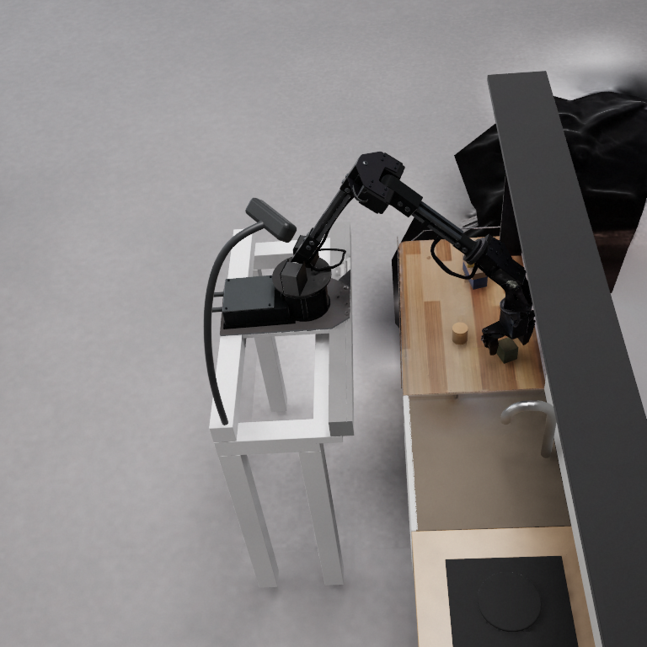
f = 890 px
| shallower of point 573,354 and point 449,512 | Point 573,354 |
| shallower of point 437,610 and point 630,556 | Point 630,556 |
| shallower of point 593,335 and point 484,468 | Point 593,335 |
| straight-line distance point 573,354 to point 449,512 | 43 cm |
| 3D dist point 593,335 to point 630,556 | 29 cm |
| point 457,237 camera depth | 141 cm |
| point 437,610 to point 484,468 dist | 25 cm |
